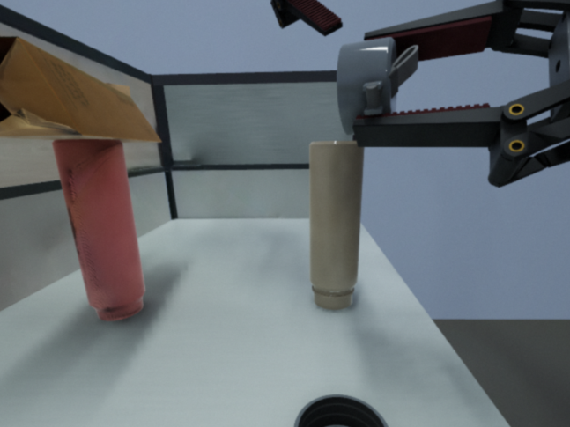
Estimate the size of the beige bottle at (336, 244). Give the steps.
Physical size ≈ 18.3 cm
Edge pixels: (336, 140), (336, 309)
Size in the image = 309 - 140 = 169 px
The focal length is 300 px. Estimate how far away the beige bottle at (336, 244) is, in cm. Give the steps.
Depth = focal length * physical size / size in the image = 300 * 18.3 / 169 = 32.5 cm
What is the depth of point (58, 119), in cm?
20.4
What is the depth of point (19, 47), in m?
0.19
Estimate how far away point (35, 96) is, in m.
0.20
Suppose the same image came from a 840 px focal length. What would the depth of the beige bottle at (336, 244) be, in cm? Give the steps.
Depth = focal length * physical size / size in the image = 840 * 18.3 / 169 = 91.0 cm
